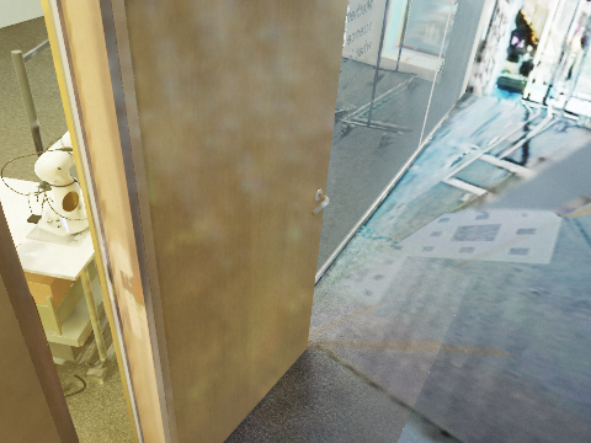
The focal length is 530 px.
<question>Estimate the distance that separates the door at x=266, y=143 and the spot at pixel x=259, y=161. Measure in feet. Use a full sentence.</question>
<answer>The distance of the door at x=266, y=143 from the spot at pixel x=259, y=161 is about 0.2 feet.</answer>
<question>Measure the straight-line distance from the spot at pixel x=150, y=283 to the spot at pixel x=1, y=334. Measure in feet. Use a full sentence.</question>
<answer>The vector from the spot at pixel x=150, y=283 to the spot at pixel x=1, y=334 has a length of 1.4 feet.</answer>
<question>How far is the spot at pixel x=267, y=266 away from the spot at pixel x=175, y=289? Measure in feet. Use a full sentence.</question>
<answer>The vector from the spot at pixel x=267, y=266 to the spot at pixel x=175, y=289 has a length of 1.7 feet.</answer>
